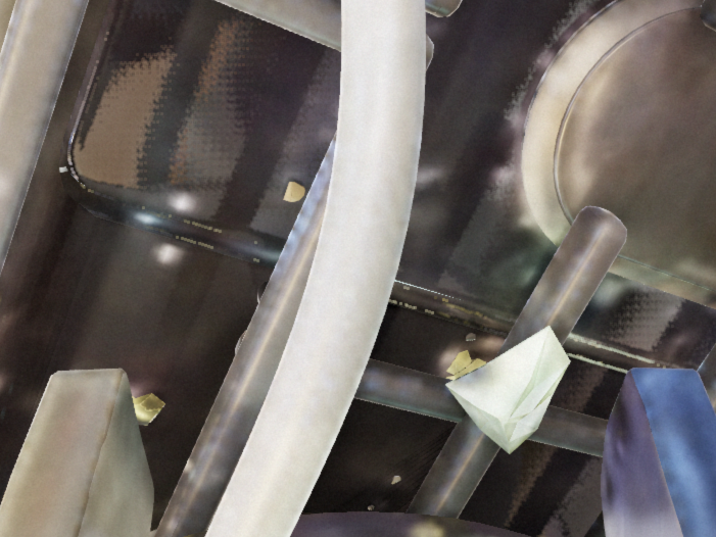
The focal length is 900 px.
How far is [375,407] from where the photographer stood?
0.259 metres

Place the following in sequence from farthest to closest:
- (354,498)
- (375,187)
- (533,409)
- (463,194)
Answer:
(354,498)
(463,194)
(533,409)
(375,187)

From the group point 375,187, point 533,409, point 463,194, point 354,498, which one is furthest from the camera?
point 354,498

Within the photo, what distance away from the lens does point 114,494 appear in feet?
0.297

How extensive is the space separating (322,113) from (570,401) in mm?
127

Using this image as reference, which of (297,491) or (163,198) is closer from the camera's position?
(297,491)

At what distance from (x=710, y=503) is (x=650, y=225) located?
16.0 centimetres

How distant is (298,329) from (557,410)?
13.4 centimetres

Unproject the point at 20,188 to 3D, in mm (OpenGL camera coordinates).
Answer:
(-59, 14, -159)

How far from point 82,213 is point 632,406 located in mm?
152

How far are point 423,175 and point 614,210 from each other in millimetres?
50

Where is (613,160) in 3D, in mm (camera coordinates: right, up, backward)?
(62, 26, -219)

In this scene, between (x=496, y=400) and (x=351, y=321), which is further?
(x=496, y=400)

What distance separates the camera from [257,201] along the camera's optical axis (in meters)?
0.213

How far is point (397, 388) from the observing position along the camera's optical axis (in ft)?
0.693

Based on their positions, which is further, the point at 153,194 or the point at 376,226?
the point at 153,194

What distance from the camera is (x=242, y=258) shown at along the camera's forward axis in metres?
0.226

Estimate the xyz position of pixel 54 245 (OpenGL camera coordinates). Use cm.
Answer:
(-7.1, 0.5, -21.2)

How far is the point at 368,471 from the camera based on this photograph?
27.0 centimetres

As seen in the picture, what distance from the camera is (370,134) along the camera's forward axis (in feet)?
0.366

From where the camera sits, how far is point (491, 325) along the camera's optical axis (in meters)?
0.252

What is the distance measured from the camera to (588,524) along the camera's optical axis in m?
0.305

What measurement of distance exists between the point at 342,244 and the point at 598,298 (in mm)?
154
